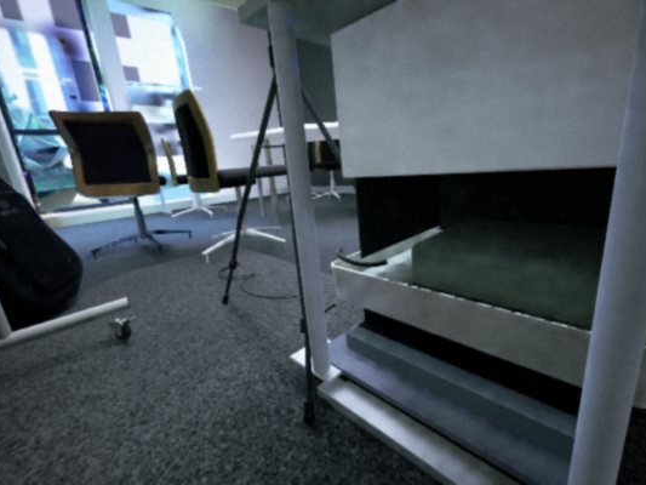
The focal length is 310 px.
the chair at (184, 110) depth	160.5 centimetres.
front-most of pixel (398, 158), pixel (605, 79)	Pixel (605, 79).
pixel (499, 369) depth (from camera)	48.3 centimetres.
